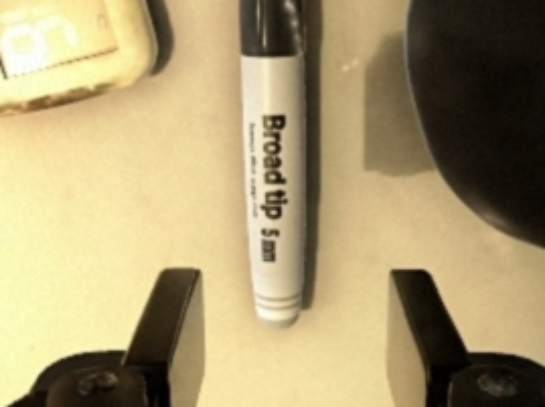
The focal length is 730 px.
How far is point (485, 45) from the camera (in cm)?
17.9
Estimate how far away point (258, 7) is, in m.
0.20
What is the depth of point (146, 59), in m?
0.21
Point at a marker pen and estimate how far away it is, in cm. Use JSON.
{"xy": [282, 13], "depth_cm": 19.9}
